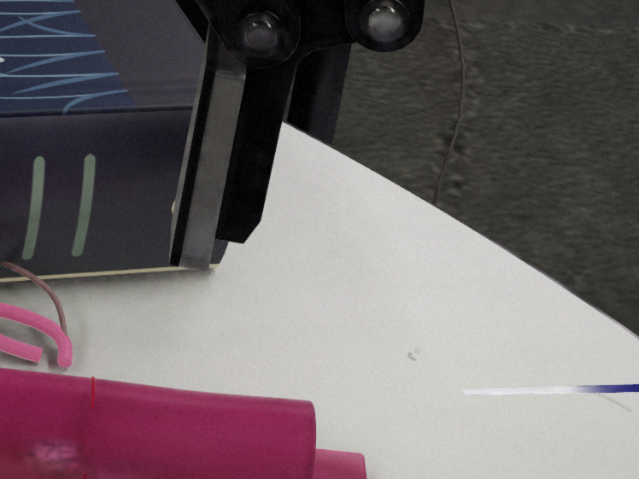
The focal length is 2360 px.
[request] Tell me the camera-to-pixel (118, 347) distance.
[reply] ~54.5 centimeters
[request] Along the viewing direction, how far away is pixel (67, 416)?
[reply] ~47.2 centimeters
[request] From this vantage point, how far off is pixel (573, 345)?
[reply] ~57.7 centimeters
